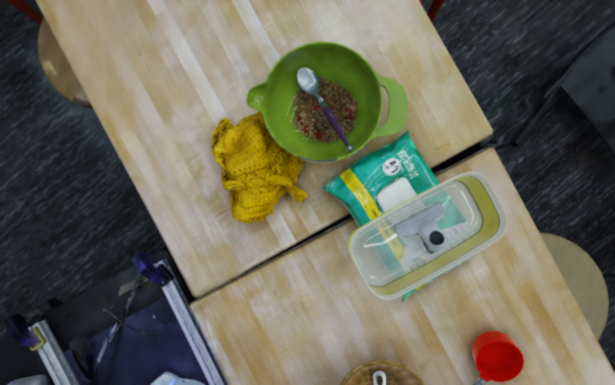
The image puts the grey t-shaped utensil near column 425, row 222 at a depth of 66.9 centimeters.
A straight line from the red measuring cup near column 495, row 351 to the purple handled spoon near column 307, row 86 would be 54.6 centimeters long.
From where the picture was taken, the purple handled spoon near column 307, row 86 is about 72.0 centimeters away.
